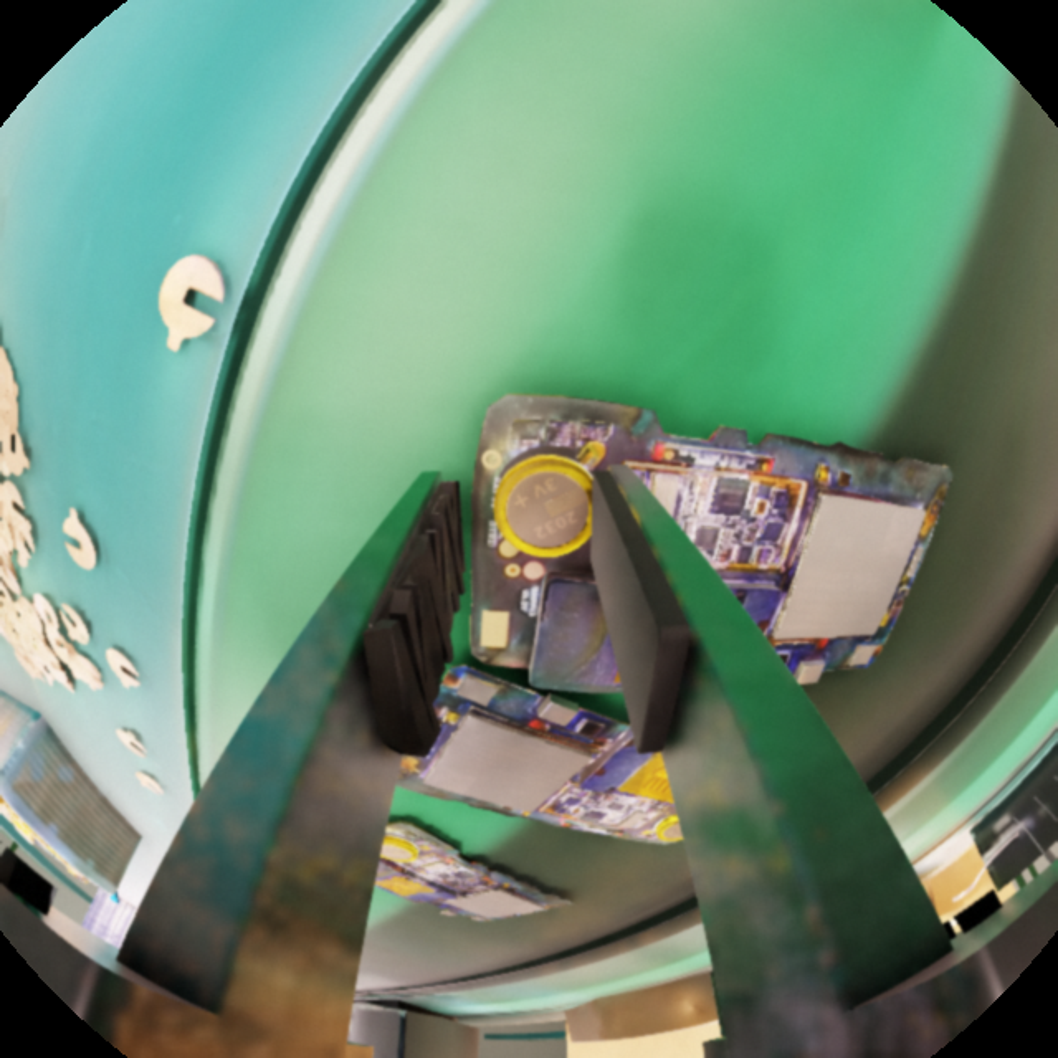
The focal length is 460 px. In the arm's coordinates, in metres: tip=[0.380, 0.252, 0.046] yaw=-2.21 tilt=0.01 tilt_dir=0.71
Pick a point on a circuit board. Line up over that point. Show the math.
Circuit board: at (450, 875)
Where the gripper would land: (526, 513)
Error right in the image: about -0.043 m
Error up in the image: about -0.188 m
Image right, in the arm's axes = (cos(yaw), sin(yaw)) = (cos(-2.21), sin(-2.21)) = (-0.597, -0.803)
Image up, in the arm's axes = (-sin(yaw), cos(yaw)) = (0.803, -0.597)
Move = error right * image right + error up * image up = -0.043 * (-0.597, -0.803) + (-0.188) * (0.803, -0.597) = (-0.125, 0.147) m
Goal = tip + move = (0.380, 0.252) + (-0.125, 0.147) = (0.255, 0.399) m
Length of the move = sqrt((-0.125)^2 + 0.147^2) = 0.193 m
Lined up to begin with (within 0.02 m)? 0.193 >= 0.02, so no
